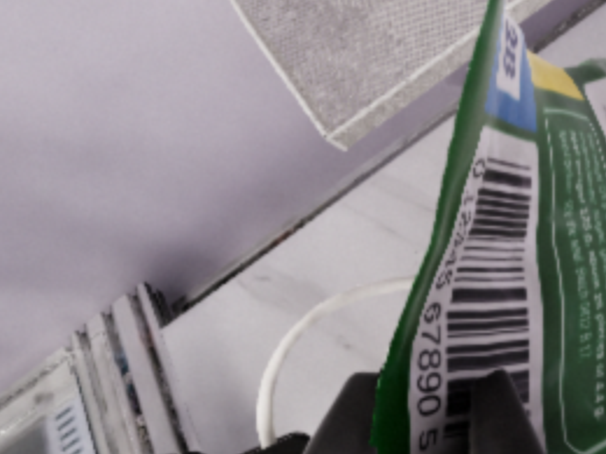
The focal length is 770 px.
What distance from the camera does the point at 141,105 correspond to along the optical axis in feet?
2.081

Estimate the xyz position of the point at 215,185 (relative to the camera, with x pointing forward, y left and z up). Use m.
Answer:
(0.722, 0.074, 0.039)

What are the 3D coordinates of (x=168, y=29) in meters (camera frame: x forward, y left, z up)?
(0.592, 0.095, 0.147)

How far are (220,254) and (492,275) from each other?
706 mm

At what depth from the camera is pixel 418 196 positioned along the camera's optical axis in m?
0.658

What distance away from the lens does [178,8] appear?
58.2 centimetres

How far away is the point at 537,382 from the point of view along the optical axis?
3.66 inches

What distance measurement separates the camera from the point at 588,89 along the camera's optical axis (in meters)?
0.114

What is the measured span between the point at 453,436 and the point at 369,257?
56.9 cm

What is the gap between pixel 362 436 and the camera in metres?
0.082

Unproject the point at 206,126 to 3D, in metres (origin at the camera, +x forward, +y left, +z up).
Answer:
(0.671, 0.077, 0.085)

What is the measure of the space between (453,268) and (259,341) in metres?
0.598

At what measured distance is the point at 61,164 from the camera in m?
0.650

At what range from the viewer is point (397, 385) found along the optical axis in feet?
0.273

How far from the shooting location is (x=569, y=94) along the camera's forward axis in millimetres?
107
